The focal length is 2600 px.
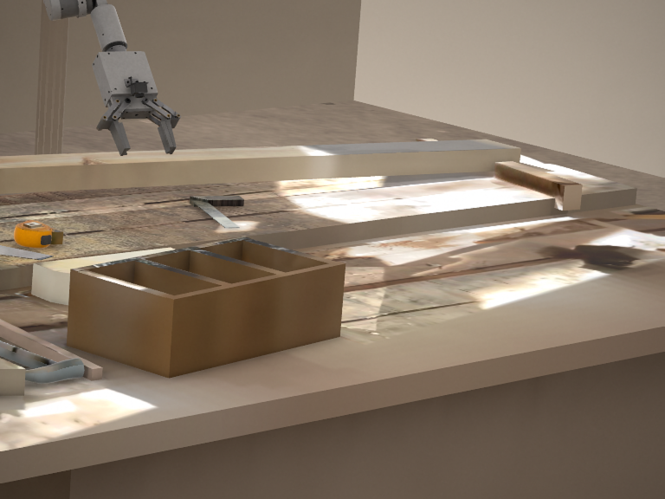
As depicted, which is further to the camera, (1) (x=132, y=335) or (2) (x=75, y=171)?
(2) (x=75, y=171)

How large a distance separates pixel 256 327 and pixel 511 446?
0.56 metres

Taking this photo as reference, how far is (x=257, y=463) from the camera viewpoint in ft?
12.89

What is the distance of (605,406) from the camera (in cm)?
443.1

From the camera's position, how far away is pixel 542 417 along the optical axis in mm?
4331

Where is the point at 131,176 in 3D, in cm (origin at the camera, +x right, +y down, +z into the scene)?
(-36.9, -13.4, 477.0)

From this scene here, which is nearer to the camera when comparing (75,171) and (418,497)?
(418,497)

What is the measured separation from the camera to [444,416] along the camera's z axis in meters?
4.17

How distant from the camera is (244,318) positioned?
3.94m

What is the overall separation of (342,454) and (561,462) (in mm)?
507

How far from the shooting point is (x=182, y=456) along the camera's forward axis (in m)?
3.83

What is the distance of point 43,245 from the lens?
4416 millimetres

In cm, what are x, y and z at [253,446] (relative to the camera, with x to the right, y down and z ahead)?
(-11.9, 29.6, 391.6)

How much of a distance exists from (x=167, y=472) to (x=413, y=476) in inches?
19.94

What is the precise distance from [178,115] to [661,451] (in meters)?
1.03

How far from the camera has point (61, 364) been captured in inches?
148.55

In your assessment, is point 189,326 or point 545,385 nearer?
point 189,326
